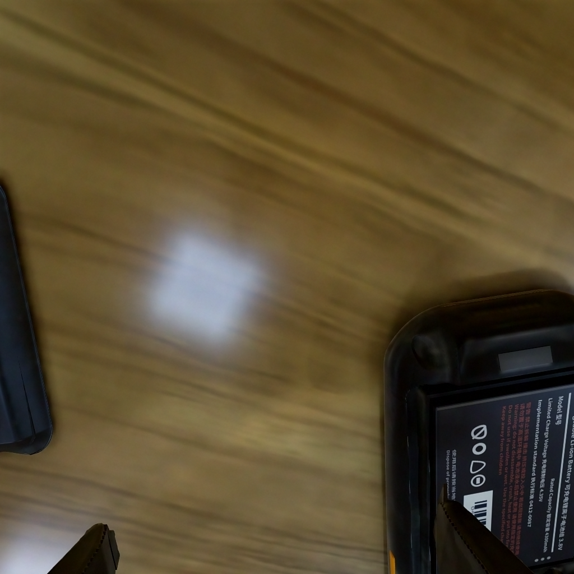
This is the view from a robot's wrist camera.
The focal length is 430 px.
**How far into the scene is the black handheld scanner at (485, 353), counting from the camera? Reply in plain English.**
In this image, the depth of the black handheld scanner at (485, 353) is roughly 4.7 in.

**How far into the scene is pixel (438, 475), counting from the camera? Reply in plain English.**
In this image, the depth of pixel (438, 475) is roughly 5.2 in.

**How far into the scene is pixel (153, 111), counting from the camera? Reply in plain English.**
In this image, the depth of pixel (153, 111) is roughly 4.4 in.

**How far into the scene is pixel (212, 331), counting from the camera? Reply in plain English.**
In this image, the depth of pixel (212, 331) is roughly 5.2 in.

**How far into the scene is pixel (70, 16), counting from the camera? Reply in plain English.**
In this image, the depth of pixel (70, 16) is roughly 4.0 in.

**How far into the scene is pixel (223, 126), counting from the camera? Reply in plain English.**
In this image, the depth of pixel (223, 126) is roughly 4.5 in.

